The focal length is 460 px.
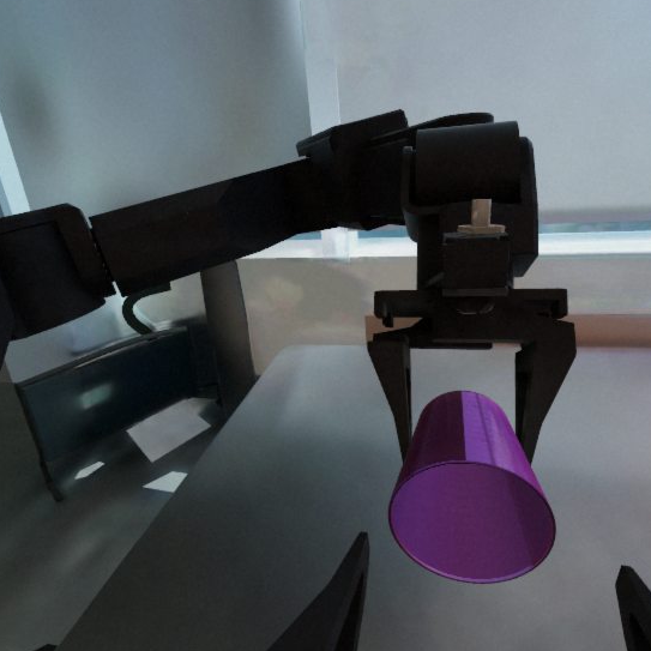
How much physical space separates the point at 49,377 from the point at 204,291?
2.024 ft

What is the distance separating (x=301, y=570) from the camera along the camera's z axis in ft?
1.49

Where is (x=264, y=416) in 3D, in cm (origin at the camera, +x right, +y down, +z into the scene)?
(-9.6, 14.3, 72.2)

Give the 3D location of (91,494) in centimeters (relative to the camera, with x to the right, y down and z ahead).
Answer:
(-86.9, 62.7, 170.3)

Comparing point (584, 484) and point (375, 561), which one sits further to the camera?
point (584, 484)

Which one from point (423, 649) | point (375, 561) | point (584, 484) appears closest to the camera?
point (423, 649)

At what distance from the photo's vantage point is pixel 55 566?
140.5cm

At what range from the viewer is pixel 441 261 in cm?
26.3

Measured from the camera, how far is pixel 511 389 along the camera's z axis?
0.74 m

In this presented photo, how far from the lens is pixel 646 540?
45.4 cm

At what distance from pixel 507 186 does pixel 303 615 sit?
0.23 metres

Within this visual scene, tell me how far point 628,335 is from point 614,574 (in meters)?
0.55

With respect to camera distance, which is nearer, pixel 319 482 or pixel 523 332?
pixel 523 332

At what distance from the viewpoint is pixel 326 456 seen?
61.7 centimetres

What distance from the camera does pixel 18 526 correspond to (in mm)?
1576

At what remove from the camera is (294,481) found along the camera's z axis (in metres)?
0.57

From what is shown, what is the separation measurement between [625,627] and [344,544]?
1.118 ft

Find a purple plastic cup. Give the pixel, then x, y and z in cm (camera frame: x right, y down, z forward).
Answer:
(458, 470), at (8.4, 9.1, 29.0)
